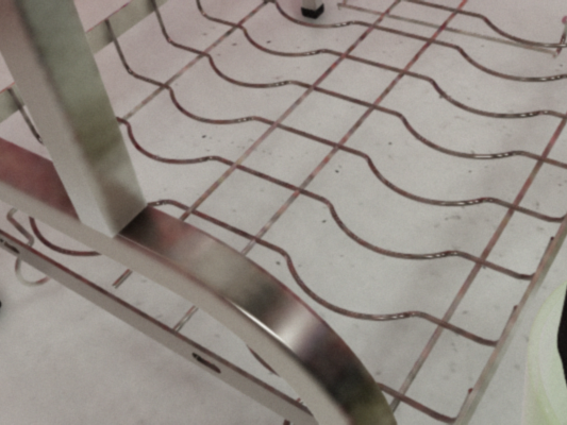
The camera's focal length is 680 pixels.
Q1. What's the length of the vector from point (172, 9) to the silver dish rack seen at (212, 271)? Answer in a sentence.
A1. A string stretched from point (172, 9) to the silver dish rack seen at (212, 271) would measure 434 mm.

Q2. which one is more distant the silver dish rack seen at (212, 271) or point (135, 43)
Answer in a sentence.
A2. Of the silver dish rack seen at (212, 271) and point (135, 43), the one farther from the camera is point (135, 43).

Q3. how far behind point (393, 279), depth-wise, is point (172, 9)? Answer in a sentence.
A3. The extra depth of point (172, 9) over point (393, 279) is 209 mm.

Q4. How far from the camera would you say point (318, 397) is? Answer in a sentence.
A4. The distance from the camera to point (318, 397) is 141 mm.

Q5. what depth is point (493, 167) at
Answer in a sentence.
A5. The depth of point (493, 167) is 368 mm.

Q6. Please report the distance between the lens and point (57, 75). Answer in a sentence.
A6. Point (57, 75) sits 120 mm from the camera.

